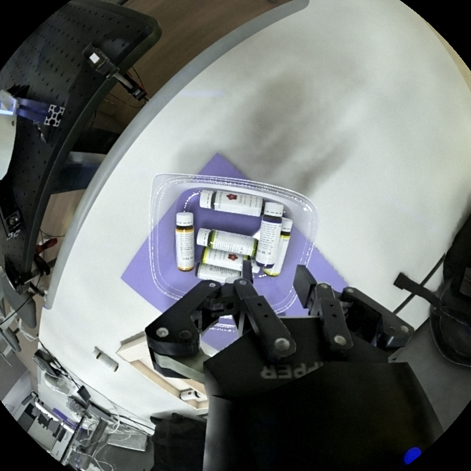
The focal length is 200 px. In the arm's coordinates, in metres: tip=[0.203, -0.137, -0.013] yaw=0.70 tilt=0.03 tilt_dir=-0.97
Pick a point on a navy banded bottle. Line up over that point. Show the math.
Navy banded bottle: at (271, 236)
Where the gripper would land: (265, 247)
Gap right in the picture ≈ 0.005 m
Gap up in the picture ≈ 0.014 m
Picture right, in the arm's axes = (cos(yaw), sin(yaw)) = (cos(0.70), sin(0.70)) = (0.765, 0.644)
Picture up, in the arm's axes = (-sin(yaw), cos(yaw)) = (-0.644, 0.765)
Move = gap right · picture right + gap up · picture up = 0.005 · (0.765, 0.644) + 0.014 · (-0.644, 0.765) = (-0.005, 0.014) m
Goal = tip + move = (0.203, -0.137) + (-0.005, 0.014) = (0.198, -0.123) m
Distance to move = √((-0.005)² + 0.014²) = 0.015 m
Lined up already (within 0.02 m)? 0.015 < 0.02, so yes
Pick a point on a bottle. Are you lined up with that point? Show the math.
Bottle: at (236, 239)
Where the gripper would land: (265, 247)
Gap right in the picture ≈ -0.033 m
Gap up in the picture ≈ 0.001 m
Picture right, in the arm's axes = (cos(yaw), sin(yaw)) = (cos(0.70), sin(0.70)) = (0.765, 0.644)
Picture up, in the arm's axes = (-sin(yaw), cos(yaw)) = (-0.644, 0.765)
Move = gap right · picture right + gap up · picture up = -0.033 · (0.765, 0.644) + 0.001 · (-0.644, 0.765) = (-0.026, -0.020) m
Goal = tip + move = (0.203, -0.137) + (-0.026, -0.020) = (0.177, -0.157) m
Distance to move = √((-0.026)² + (-0.020)²) = 0.033 m
Lined up (within 0.02 m)? 0.033 ≥ 0.02, so no
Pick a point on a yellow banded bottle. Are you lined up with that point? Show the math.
Yellow banded bottle: at (235, 259)
Where the gripper would land: (265, 247)
Gap right in the picture ≈ -0.033 m
Gap up in the picture ≈ -0.026 m
Picture right, in the arm's axes = (cos(yaw), sin(yaw)) = (cos(0.70), sin(0.70)) = (0.765, 0.644)
Picture up, in the arm's axes = (-sin(yaw), cos(yaw)) = (-0.644, 0.765)
Move = gap right · picture right + gap up · picture up = -0.033 · (0.765, 0.644) + (-0.026) · (-0.644, 0.765) = (-0.009, -0.041) m
Goal = tip + move = (0.203, -0.137) + (-0.009, -0.041) = (0.194, -0.178) m
Distance to move = √((-0.009)² + (-0.041)²) = 0.042 m
Lined up (within 0.02 m)? 0.042 ≥ 0.02, so no
